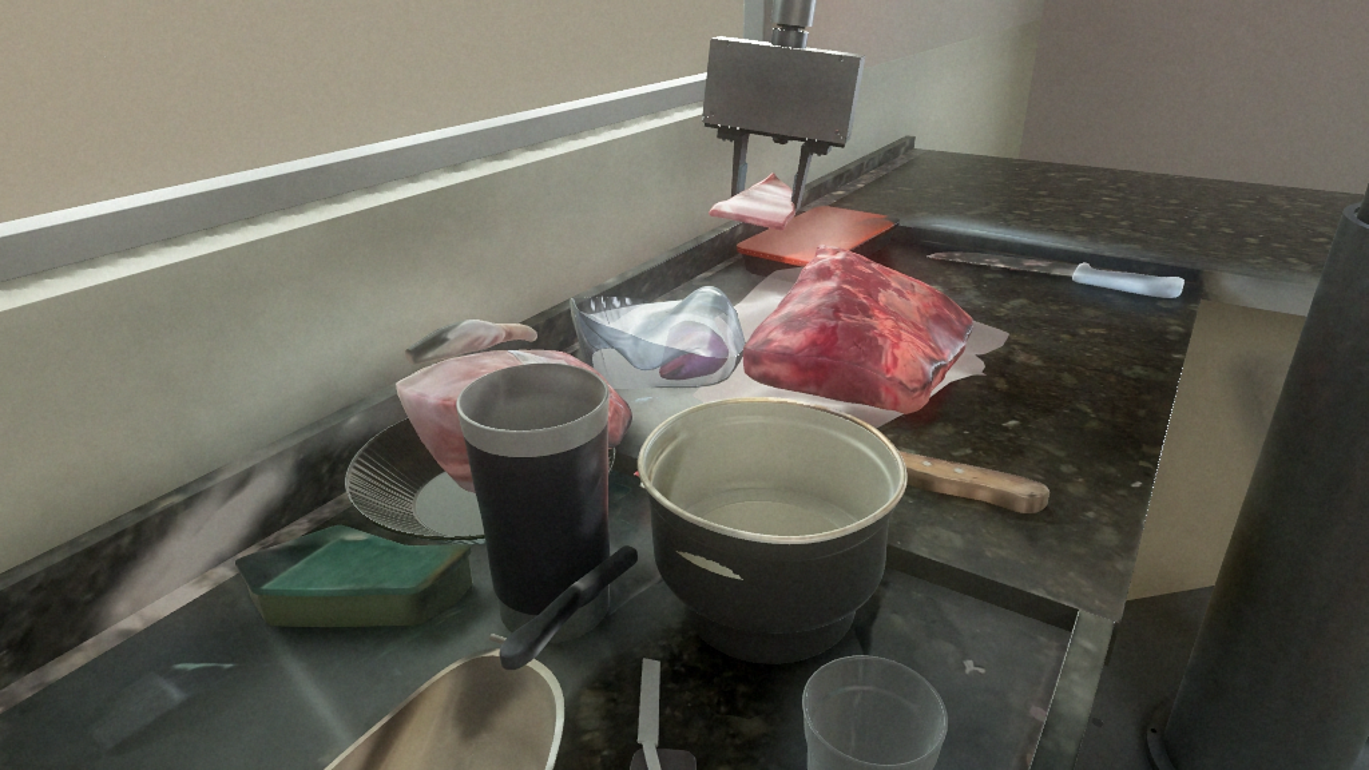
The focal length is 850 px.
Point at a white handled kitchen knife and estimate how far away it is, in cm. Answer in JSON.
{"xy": [1129, 281], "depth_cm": 112.9}
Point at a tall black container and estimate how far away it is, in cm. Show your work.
Location: (542, 538)
Endpoints: (478, 505), (608, 479)
Apparent size = √((608 - 478)² + (505 - 479)²) = 133 px
Actual size ≈ 8.6 cm
Distance from the camera = focal length × actual size / apparent size = 850 × 8.6 / 133 = 55.0 cm
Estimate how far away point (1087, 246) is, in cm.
125.3
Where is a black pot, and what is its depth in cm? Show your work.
Location: (785, 511)
Endpoints: (724, 653), (790, 399)
Apparent size = √((790 - 724)² + (653 - 399)²) = 262 px
Actual size ≈ 19.3 cm
Distance from the camera = focal length × actual size / apparent size = 850 × 19.3 / 262 = 62.6 cm
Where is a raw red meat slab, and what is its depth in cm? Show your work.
Location: (857, 305)
Endpoints: (778, 305), (944, 377)
Apparent size = √((944 - 778)² + (377 - 305)²) = 181 px
Actual size ≈ 19.2 cm
Distance from the camera = focal length × actual size / apparent size = 850 × 19.2 / 181 = 90.2 cm
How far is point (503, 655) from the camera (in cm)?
47.2
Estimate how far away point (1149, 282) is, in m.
1.116
